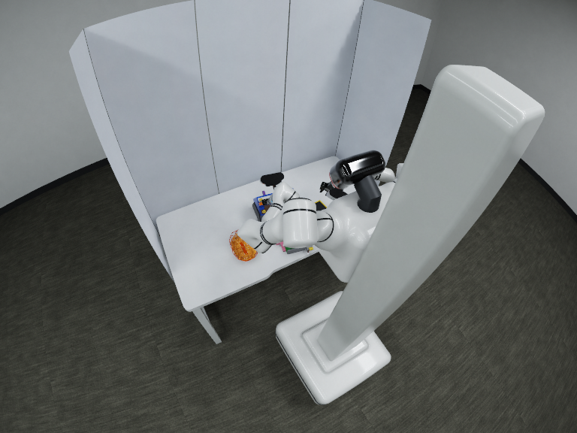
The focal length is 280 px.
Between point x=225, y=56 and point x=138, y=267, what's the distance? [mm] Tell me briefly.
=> About 1742 mm, straight-line.
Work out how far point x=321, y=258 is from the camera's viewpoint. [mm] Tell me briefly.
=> 2178 mm from the camera.
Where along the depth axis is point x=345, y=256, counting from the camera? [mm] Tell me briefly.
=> Estimated at 800 mm.
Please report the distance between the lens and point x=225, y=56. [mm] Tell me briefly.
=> Estimated at 1009 mm.
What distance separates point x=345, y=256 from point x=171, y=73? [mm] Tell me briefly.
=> About 939 mm.
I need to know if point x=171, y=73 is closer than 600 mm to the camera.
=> no
